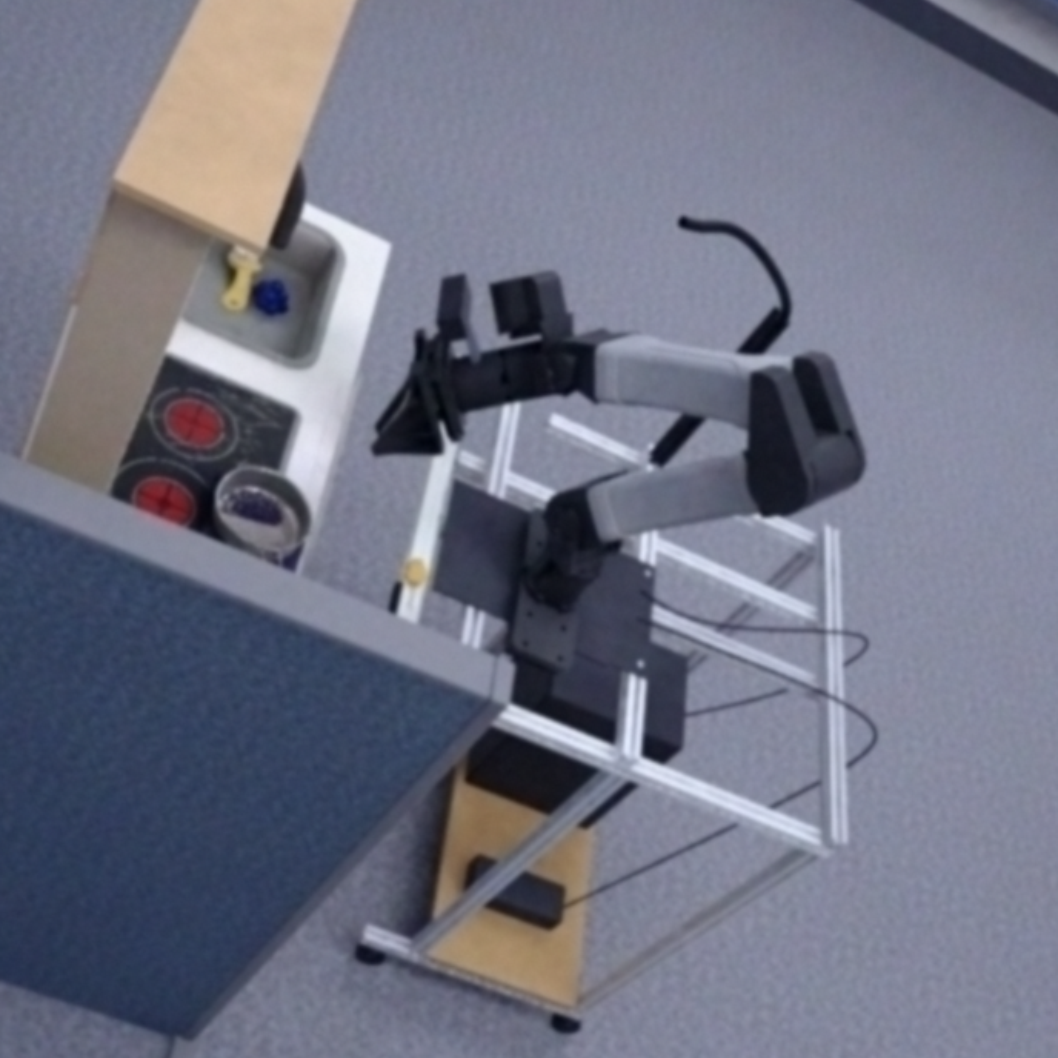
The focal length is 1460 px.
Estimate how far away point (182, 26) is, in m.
2.906
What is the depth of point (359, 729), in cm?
122.0
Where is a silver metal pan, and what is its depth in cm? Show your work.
Location: (297, 532)
Endpoints: (216, 493), (310, 532)
Apparent size = √((310 - 216)² + (532 - 493)²) = 102 px
Real size ≈ 9.8 cm
Depth = focal length · real size / apparent size = 1460 · 9.8 / 102 = 140.3 cm
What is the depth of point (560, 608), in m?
1.527
